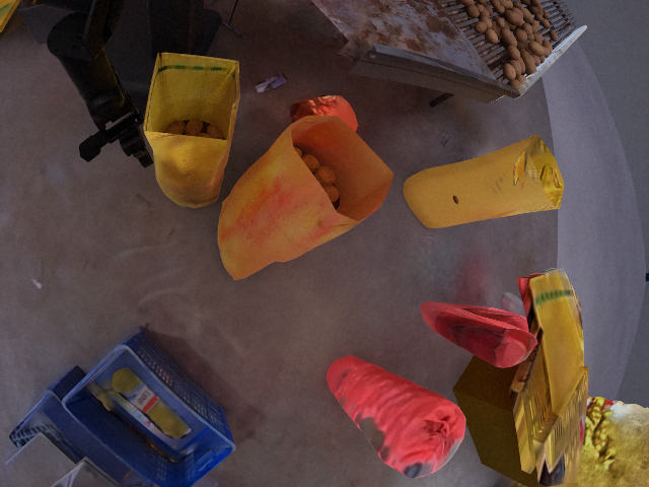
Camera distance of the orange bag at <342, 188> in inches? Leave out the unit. 39.4
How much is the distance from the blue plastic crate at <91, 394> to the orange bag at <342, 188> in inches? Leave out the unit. 46.5
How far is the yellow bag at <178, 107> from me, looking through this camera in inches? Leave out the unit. 28.8
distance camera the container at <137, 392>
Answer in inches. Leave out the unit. 36.7
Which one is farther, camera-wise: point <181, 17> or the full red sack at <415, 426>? full red sack at <415, 426>
